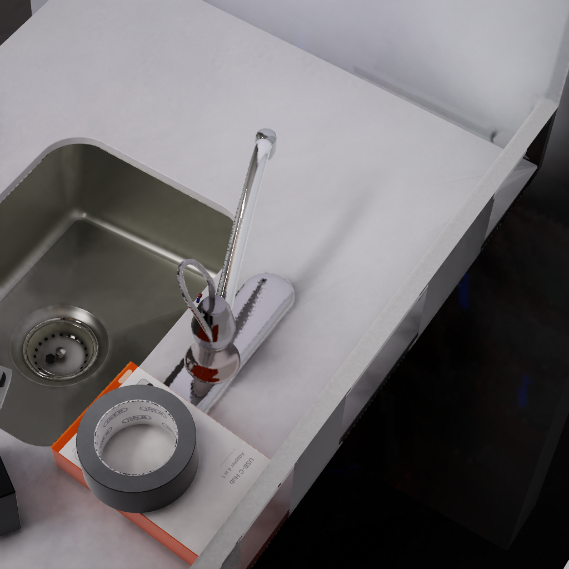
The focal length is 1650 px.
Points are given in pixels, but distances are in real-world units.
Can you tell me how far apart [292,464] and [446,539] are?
109.7 cm

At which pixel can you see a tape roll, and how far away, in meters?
(114, 406), 1.603 meters

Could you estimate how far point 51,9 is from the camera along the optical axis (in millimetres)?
2061

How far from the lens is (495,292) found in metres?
2.16

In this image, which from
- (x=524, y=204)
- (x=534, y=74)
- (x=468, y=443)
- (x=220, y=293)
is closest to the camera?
(x=220, y=293)

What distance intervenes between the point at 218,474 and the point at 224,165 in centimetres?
44.6

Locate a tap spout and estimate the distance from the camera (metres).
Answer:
(247, 202), 1.736 metres

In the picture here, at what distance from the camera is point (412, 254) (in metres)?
1.86

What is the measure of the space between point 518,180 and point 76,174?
1.745ft

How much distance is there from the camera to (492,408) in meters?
2.35

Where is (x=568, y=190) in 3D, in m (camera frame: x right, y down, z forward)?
(0.336, -0.111, 1.951)

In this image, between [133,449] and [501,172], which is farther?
[501,172]

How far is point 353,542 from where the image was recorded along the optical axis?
2601 millimetres

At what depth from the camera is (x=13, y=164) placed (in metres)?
1.91

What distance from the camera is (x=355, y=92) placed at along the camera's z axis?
2.00 meters

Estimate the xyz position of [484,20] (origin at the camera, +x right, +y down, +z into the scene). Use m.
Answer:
(0.223, -0.294, 1.837)

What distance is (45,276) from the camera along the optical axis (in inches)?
78.95

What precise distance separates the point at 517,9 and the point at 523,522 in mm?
1072

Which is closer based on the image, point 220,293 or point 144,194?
point 220,293
